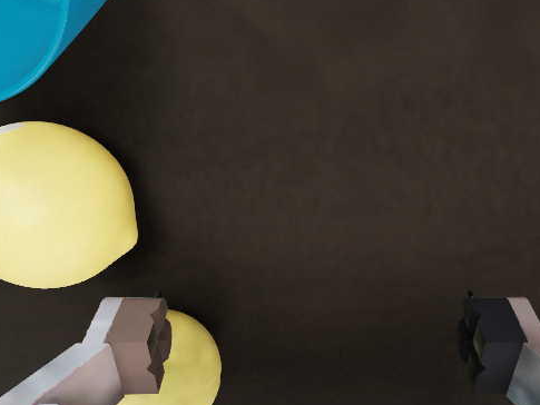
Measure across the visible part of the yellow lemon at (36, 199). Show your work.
Real span ≈ 6.6 cm
Edges: (0, 126), (77, 282)
Span in the image = √((77 − 0)² + (282 − 126)²) = 174 px
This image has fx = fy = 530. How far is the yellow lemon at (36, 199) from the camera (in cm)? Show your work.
Depth = focal length × real span ÷ span in the image = 530 × 6.6 ÷ 174 = 20.1 cm
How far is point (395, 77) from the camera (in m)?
0.220
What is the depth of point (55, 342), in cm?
31.1
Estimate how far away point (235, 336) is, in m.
0.304
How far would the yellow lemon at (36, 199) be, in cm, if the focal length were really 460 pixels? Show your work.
Depth = focal length × real span ÷ span in the image = 460 × 6.6 ÷ 174 = 17.4 cm
